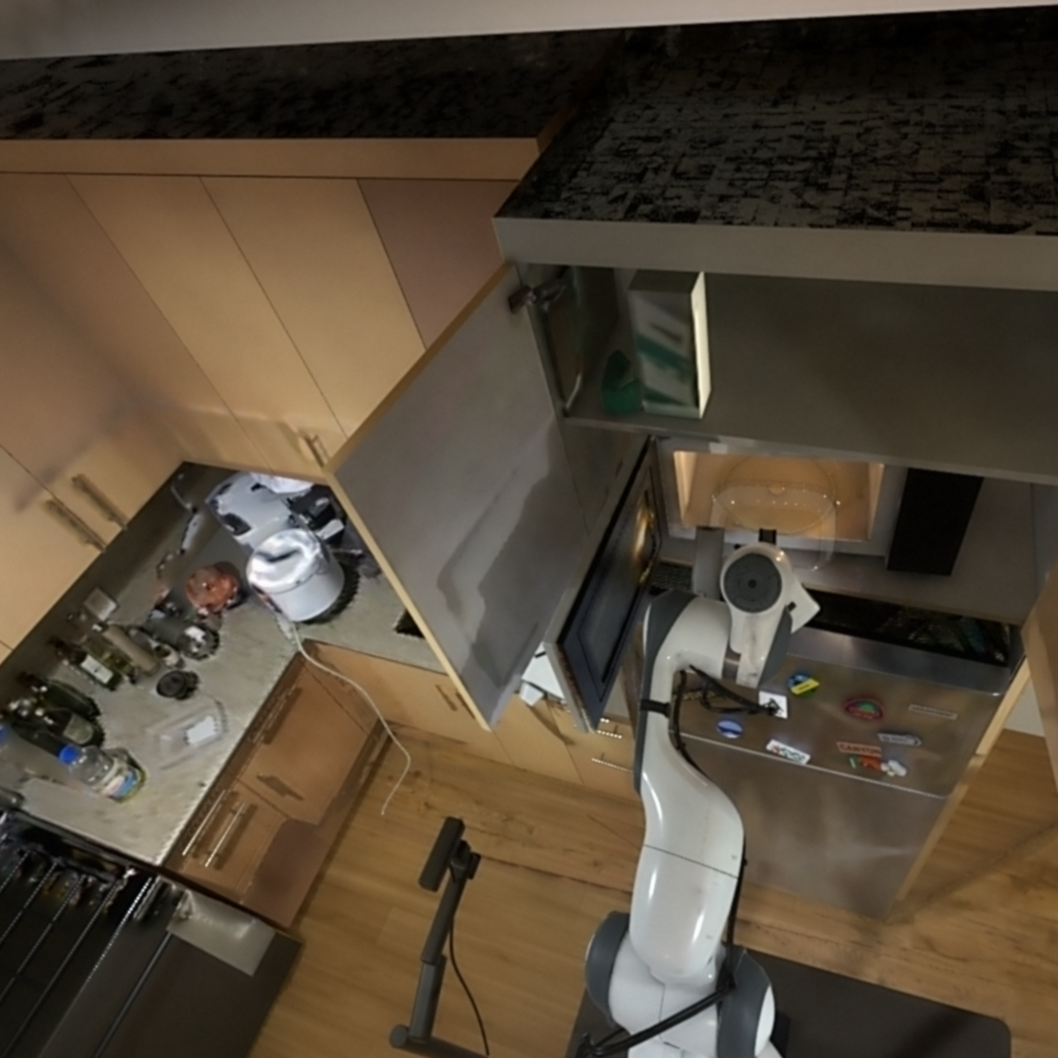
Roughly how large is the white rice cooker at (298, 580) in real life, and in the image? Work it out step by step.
Physical size ≈ 29.6 cm
Edge pixels: (269, 538), (320, 612)
Apparent size = √((320 - 269)² + (612 - 538)²) = 90 px
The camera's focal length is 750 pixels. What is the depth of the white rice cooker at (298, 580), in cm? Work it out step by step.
Distance = focal length × physical size / apparent size = 750 × 29.6 / 90 = 246.7 cm
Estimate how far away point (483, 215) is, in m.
1.258
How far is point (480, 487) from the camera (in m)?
1.068
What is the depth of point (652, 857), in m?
0.822
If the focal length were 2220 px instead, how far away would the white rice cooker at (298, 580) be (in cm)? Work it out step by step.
Distance = focal length × physical size / apparent size = 2220 × 29.6 / 90 = 730.1 cm
